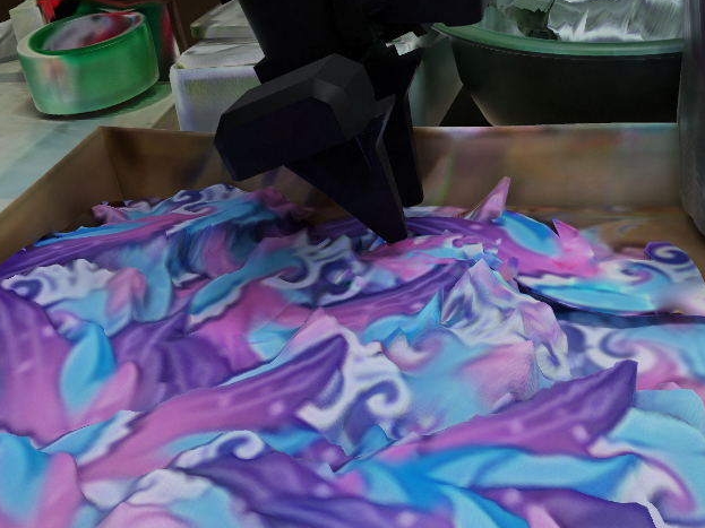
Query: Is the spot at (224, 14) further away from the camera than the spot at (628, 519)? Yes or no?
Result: Yes
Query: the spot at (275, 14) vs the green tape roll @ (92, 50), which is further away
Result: green tape roll @ (92, 50)
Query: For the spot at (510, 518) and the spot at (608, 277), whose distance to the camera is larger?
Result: spot at (608, 277)
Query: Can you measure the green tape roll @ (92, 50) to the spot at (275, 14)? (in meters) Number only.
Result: 0.347
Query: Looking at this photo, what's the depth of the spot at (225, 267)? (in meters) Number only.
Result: 0.486
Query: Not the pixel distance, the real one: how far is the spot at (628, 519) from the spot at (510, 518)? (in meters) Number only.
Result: 0.035
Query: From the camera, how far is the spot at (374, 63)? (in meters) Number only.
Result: 0.484
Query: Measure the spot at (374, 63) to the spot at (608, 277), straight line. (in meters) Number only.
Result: 0.155
